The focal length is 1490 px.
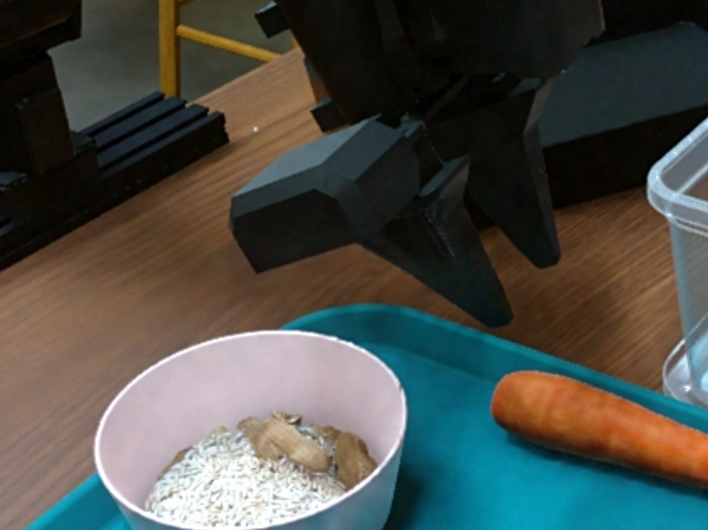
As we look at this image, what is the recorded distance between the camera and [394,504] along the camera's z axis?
0.592m

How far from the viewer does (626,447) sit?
581mm

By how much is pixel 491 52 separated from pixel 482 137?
3.43 inches

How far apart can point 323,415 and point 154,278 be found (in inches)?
6.99

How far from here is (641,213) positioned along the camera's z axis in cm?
76.6

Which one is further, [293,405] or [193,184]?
[193,184]

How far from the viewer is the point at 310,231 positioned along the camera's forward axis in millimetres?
489

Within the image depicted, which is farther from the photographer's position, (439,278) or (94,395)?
(94,395)

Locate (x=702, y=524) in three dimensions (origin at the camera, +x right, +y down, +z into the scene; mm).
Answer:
(131, 98, 566)

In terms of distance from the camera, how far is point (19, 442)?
0.661 m

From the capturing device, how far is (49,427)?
0.667m

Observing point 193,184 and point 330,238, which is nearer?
point 330,238

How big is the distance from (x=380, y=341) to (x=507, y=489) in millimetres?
115

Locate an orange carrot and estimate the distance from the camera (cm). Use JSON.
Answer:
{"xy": [655, 438], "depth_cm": 57.6}

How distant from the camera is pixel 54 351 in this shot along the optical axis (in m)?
0.717

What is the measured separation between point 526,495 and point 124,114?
40.4 centimetres

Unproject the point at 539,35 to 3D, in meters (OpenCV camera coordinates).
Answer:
(0.061, -0.075, 0.489)

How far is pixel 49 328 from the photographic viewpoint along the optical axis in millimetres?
735

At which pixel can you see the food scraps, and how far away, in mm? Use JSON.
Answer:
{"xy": [347, 457], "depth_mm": 602}

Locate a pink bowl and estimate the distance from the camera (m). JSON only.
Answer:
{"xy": [164, 410], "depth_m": 0.609}
